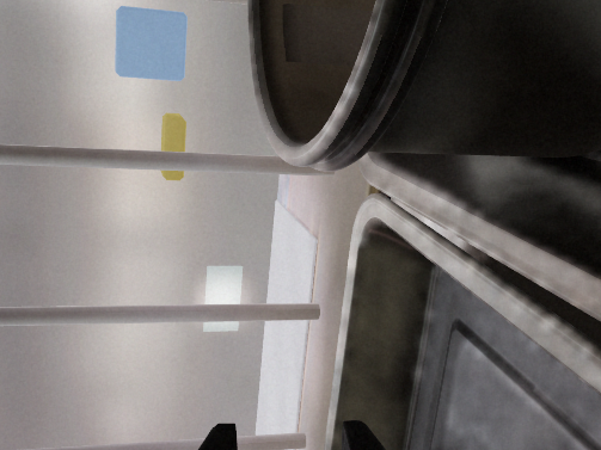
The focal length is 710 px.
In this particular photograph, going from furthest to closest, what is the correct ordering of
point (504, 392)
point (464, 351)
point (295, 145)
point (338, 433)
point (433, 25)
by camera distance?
point (338, 433) → point (464, 351) → point (504, 392) → point (295, 145) → point (433, 25)

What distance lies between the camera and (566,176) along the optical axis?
25.2 centimetres

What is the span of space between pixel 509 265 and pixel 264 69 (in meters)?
0.126

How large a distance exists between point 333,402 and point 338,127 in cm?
23.5

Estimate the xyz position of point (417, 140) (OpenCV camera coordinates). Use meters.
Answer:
(0.035, -0.025, 0.210)

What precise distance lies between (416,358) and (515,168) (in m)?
0.134

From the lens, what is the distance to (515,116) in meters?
0.199

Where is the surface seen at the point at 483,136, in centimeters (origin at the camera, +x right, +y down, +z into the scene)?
(5.4, -2.6, 21.0)

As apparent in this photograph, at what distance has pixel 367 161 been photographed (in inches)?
13.22

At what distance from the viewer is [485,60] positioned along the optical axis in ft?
0.581

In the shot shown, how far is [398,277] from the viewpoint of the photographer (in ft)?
1.172

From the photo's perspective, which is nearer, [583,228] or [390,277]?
[583,228]

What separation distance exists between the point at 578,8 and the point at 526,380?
0.156 meters

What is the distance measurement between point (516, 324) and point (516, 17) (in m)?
0.096

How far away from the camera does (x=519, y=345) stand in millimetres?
282

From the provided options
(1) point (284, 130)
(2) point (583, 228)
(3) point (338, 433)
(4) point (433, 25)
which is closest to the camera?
(4) point (433, 25)

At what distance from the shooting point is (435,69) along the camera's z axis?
177 millimetres

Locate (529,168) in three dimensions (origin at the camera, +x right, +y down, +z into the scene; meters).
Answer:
(0.087, -0.021, 0.269)

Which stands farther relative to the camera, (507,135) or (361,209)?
(361,209)

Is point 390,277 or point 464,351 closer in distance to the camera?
point 464,351

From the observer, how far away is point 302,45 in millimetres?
294

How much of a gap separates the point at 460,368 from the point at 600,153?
0.125 metres

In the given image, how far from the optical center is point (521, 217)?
0.738 ft
